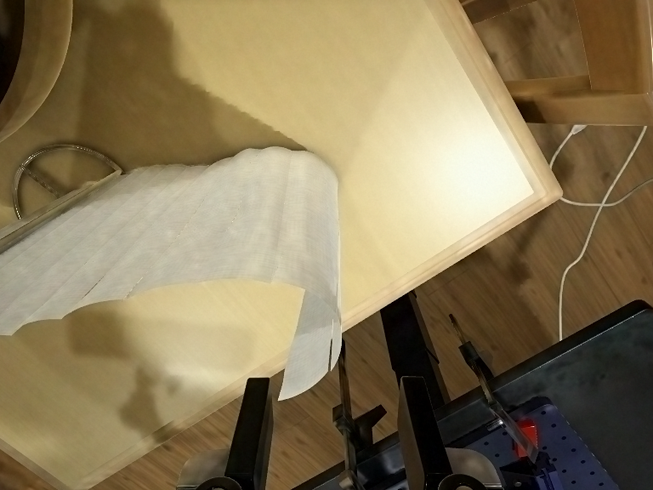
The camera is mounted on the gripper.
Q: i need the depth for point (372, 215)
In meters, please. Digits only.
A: 0.45
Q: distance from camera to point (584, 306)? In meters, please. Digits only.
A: 1.40
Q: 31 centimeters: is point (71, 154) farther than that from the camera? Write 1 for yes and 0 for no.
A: 1
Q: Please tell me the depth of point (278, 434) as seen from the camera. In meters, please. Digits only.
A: 1.62
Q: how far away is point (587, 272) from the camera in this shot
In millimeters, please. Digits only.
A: 1347
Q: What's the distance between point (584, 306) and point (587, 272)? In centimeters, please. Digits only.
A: 12
